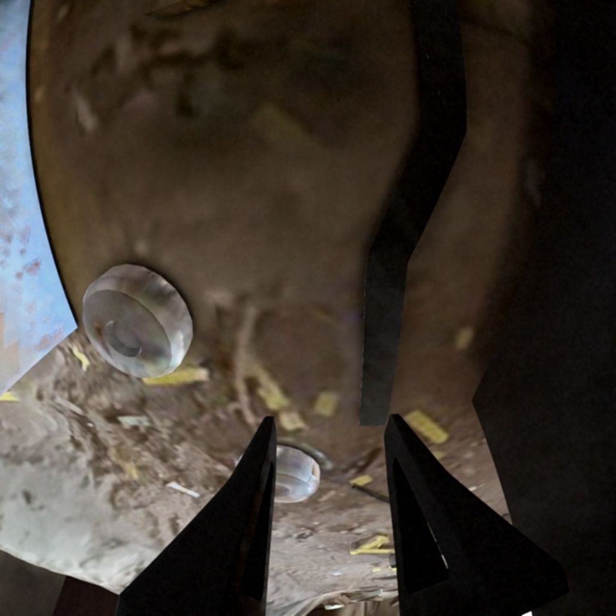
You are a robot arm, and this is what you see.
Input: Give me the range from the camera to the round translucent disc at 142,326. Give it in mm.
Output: 162 millimeters
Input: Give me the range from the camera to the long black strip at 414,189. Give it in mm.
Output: 131 millimeters
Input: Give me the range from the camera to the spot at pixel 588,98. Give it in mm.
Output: 63 millimeters
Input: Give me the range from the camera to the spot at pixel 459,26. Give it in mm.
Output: 89 millimeters
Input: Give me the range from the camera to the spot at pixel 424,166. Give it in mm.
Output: 125 millimeters
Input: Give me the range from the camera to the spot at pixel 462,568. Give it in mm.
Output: 42 millimeters
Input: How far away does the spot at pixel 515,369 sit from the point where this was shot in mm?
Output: 128 millimeters
